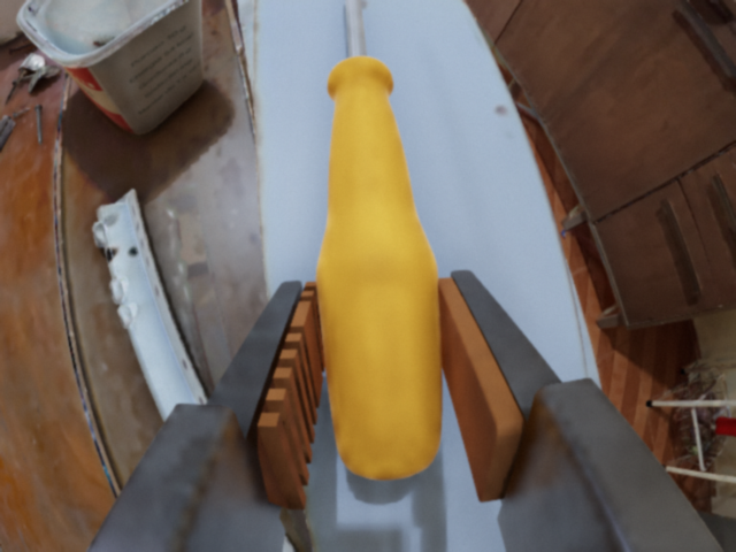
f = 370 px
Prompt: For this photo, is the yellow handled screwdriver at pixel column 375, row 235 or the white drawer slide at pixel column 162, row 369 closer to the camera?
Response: The yellow handled screwdriver.

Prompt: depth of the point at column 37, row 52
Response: Approx. 185 mm.

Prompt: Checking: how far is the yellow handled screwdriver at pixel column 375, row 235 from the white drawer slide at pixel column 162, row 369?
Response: Approx. 147 mm.

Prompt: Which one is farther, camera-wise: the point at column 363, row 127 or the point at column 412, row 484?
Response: The point at column 412, row 484.

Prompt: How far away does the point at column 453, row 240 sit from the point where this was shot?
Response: Approx. 114 mm.

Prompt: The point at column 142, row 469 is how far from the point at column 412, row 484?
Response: Approx. 91 mm.

